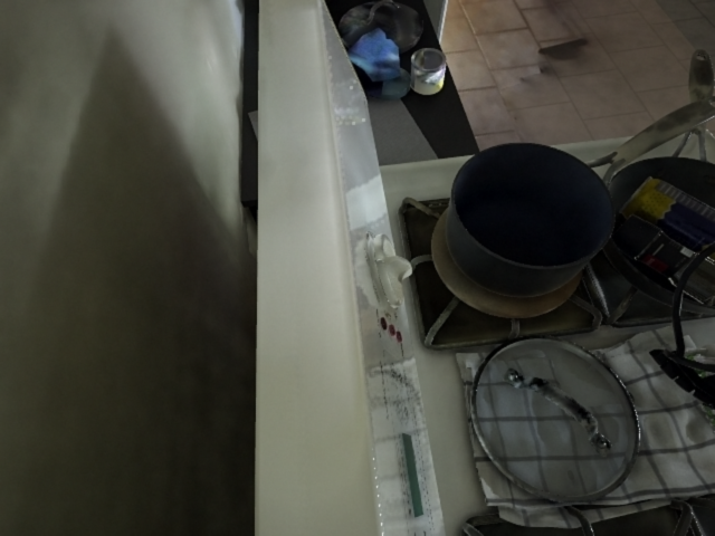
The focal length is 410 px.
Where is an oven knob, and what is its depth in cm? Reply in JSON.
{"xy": [390, 284], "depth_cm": 28.5}
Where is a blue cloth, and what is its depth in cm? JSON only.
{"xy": [383, 54], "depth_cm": 100.6}
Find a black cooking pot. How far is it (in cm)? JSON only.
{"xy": [505, 207], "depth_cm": 53.2}
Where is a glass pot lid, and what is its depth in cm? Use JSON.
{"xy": [577, 426], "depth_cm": 41.7}
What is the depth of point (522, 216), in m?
0.524
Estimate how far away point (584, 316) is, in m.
0.508
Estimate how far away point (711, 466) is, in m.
0.411
